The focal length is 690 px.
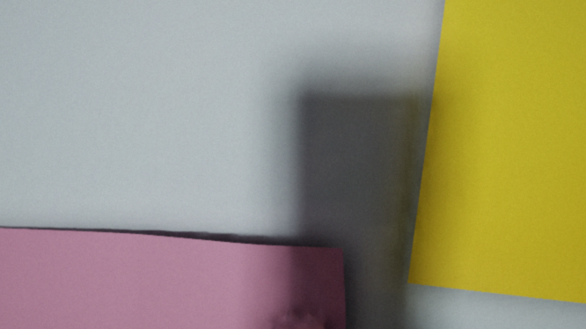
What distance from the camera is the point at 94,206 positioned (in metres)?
0.12

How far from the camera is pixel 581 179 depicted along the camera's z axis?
4.59 inches

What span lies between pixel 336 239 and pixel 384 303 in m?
0.01

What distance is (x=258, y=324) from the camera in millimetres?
110

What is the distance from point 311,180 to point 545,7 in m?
0.05

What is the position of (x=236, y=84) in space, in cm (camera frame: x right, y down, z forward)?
(-1.0, -1.4, 12.1)

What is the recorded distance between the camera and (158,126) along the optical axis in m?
0.12

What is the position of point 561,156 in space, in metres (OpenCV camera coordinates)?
(0.045, -0.001, 0.116)

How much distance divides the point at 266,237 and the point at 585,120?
2.29 inches

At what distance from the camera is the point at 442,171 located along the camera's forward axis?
117 millimetres

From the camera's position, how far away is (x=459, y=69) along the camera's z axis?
4.54 inches

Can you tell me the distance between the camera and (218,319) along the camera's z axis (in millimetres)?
113

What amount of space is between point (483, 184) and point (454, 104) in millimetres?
15

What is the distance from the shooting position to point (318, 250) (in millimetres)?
109

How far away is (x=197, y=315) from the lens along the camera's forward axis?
0.377 feet

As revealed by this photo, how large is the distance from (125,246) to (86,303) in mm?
13

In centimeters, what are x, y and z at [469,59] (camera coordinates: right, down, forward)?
(2.9, -1.7, 11.5)

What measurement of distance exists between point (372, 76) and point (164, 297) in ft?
0.17
